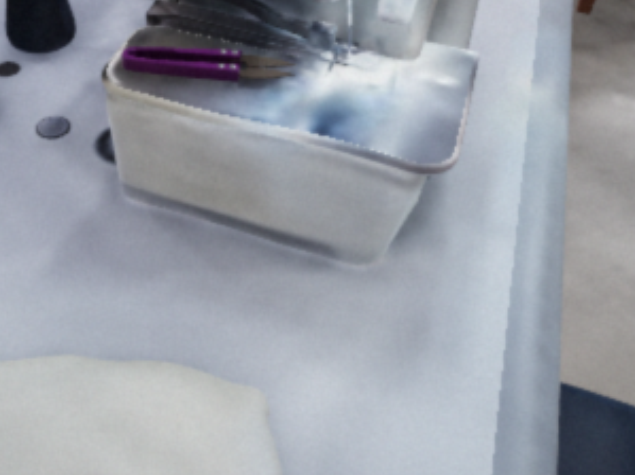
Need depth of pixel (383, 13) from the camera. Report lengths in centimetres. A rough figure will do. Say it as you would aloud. Thirty-nine centimetres
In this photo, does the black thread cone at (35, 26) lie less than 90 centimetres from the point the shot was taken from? Yes
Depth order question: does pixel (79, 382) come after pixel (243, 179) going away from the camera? No
